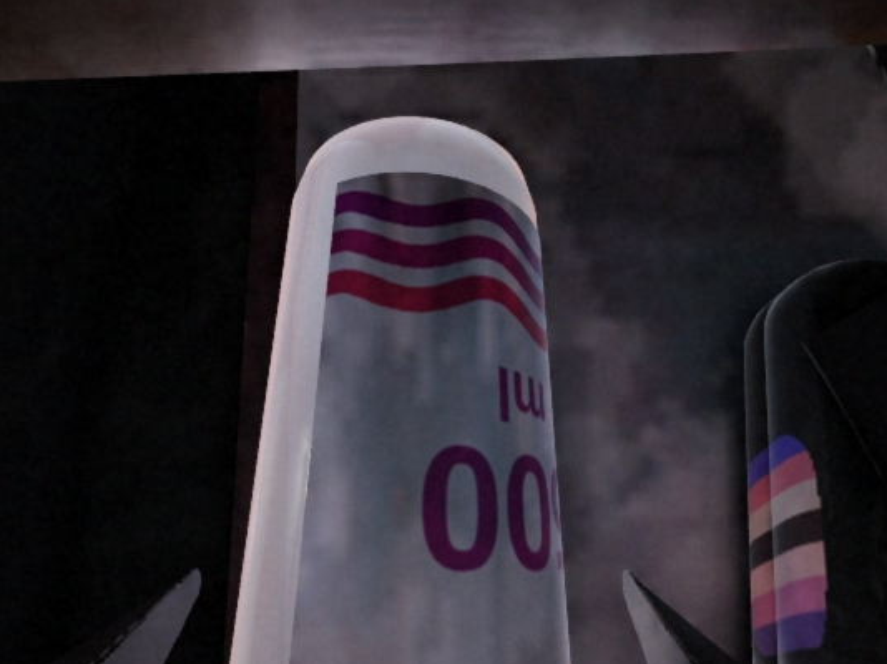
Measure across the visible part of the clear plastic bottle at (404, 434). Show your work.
True span ~ 5.5 cm
Endpoints: (260, 434), (554, 434)
Span in pixels = 554 - 260 = 294 px
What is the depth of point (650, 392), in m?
0.154
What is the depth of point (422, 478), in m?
0.084
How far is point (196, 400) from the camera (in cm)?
16.2
